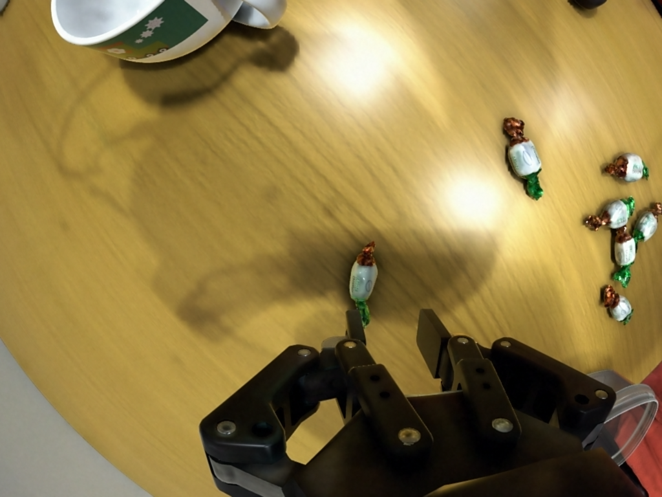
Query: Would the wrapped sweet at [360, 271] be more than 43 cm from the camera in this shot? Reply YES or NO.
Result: NO
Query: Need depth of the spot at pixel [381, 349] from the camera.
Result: 23.6 cm
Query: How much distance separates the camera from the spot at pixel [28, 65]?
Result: 18.9 cm
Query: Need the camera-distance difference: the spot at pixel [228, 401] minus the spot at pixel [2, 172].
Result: -14.0 cm
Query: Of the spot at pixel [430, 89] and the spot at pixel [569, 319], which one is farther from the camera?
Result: the spot at pixel [569, 319]
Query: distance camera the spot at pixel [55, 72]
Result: 19.2 cm
